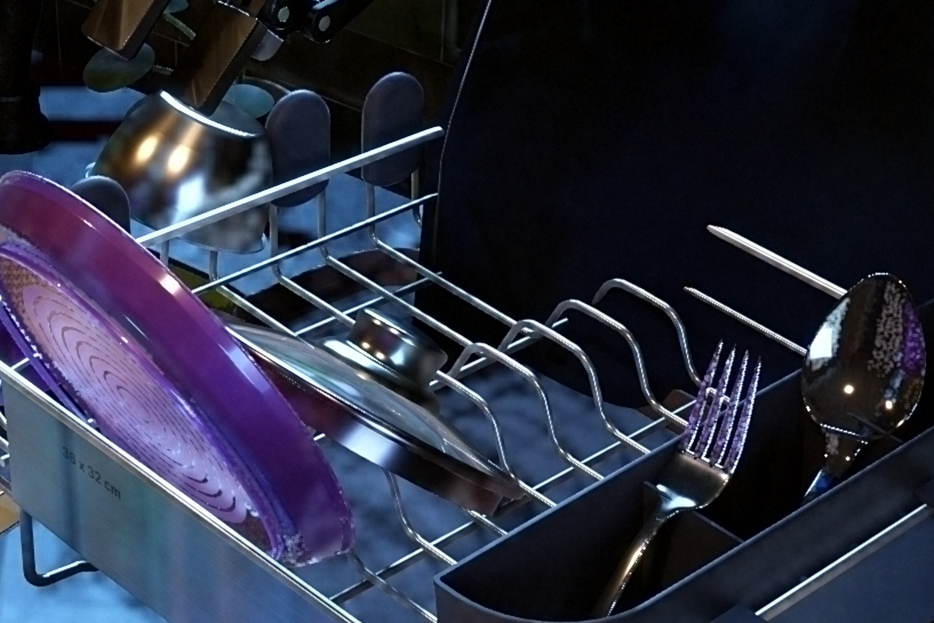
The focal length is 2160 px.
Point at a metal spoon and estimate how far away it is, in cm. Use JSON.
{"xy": [846, 356], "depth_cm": 84.4}
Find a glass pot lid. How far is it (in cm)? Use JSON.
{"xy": [352, 390], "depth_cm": 85.5}
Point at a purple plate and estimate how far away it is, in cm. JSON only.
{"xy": [68, 289], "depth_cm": 72.5}
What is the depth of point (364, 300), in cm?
114.1
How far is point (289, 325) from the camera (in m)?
1.115
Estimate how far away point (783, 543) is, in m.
0.772
